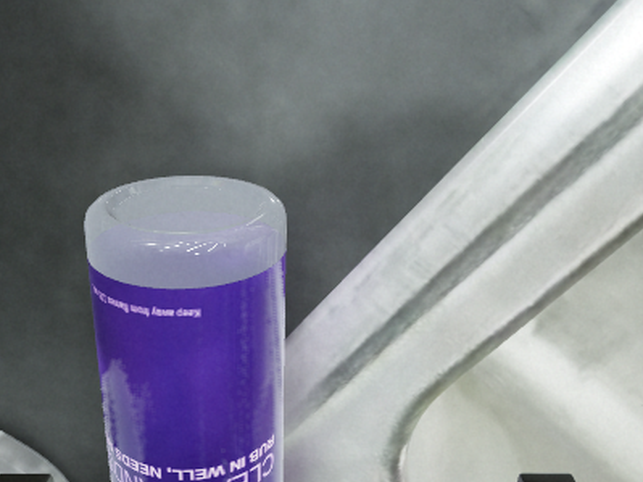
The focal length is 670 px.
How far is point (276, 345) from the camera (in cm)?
16.5
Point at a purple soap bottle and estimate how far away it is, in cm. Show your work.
Position in the image: (218, 392)
Edge pixels: (97, 355), (283, 355)
Apparent size = 283 - 97 = 186 px
True size ≈ 4.5 cm
Depth = focal length · true size / apparent size = 670 · 4.5 / 186 = 16.2 cm
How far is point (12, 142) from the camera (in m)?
0.19
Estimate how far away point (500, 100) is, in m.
0.16
